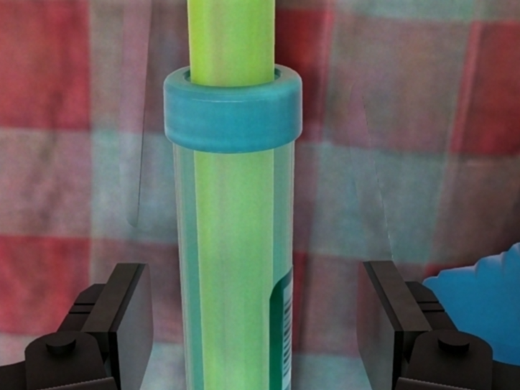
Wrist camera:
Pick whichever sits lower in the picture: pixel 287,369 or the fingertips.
pixel 287,369
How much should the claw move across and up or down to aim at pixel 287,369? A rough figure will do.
1 cm to the right and 2 cm down
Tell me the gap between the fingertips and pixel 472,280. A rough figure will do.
6 cm
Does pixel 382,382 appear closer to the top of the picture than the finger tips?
no
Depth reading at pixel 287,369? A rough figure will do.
17 cm
